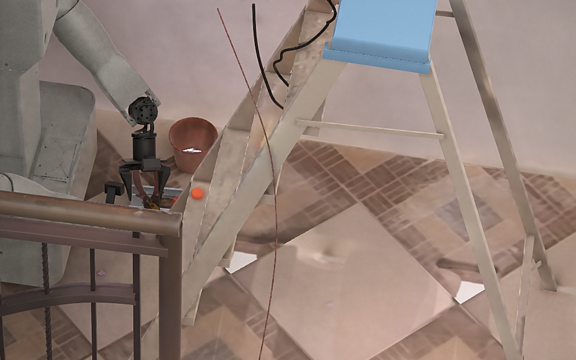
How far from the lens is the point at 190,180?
497.8 cm

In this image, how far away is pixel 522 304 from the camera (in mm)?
4775

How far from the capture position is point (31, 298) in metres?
4.43

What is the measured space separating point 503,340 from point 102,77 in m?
1.18

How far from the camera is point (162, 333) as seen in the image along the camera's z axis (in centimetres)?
445.0

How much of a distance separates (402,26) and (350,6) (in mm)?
113

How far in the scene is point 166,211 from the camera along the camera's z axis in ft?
13.75

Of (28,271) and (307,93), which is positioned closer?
(307,93)

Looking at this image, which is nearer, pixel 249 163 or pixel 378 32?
pixel 378 32

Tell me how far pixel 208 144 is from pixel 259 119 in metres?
0.79

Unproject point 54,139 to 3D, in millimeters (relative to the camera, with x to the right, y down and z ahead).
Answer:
(-569, -98, 4994)

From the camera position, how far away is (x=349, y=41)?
4.01 meters

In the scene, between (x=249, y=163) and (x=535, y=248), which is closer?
(x=249, y=163)

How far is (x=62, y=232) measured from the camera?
13.914ft

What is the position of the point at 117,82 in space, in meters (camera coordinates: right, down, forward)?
(-0.414, -0.235, 4.970)

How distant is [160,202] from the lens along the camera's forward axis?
5181 millimetres

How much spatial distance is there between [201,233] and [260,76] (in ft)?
1.24
